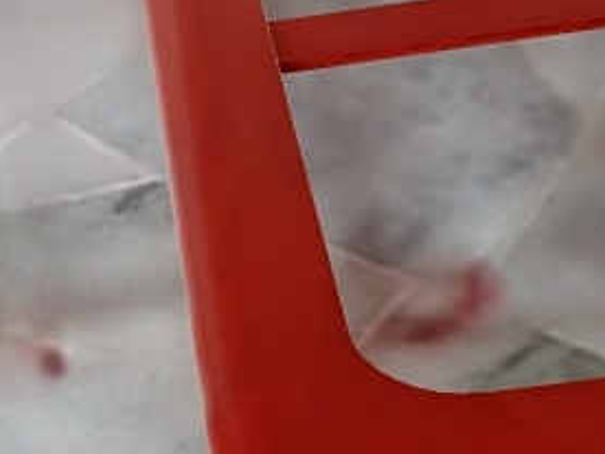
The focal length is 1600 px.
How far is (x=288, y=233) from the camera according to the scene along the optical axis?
67.8 cm

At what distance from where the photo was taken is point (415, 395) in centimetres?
59.0

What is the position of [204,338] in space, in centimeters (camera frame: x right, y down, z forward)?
(-4.0, 4.6, 64.9)

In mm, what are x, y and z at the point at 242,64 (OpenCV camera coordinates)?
(-30, -80, 790)

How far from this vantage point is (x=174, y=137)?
77.2 centimetres

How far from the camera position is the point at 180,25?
83.5cm

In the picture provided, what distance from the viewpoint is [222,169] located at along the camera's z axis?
0.72 m

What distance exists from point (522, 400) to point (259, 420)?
0.10 meters

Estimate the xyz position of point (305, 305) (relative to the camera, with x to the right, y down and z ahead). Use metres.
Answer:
(0.001, 0.032, 0.639)

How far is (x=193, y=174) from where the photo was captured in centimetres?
73.2

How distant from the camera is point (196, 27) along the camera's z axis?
2.707 ft

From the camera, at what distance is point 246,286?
2.145ft

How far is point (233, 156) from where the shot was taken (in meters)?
0.73
